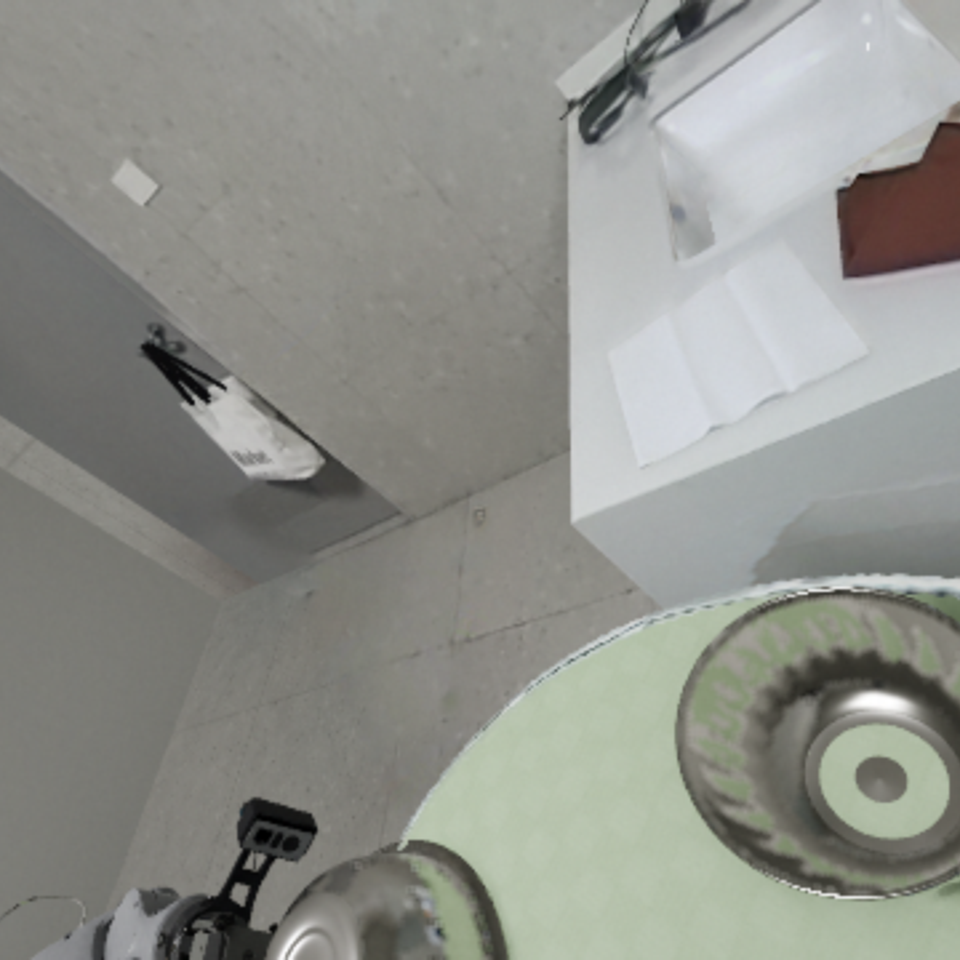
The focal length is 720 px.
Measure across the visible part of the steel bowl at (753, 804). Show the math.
Actual size ≈ 14.1 cm
Edges: (853, 586), (853, 900)
Apparent size = 900 − 586 = 314 px
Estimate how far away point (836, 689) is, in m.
0.389
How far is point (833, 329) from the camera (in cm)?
64.2
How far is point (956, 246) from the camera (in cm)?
59.3
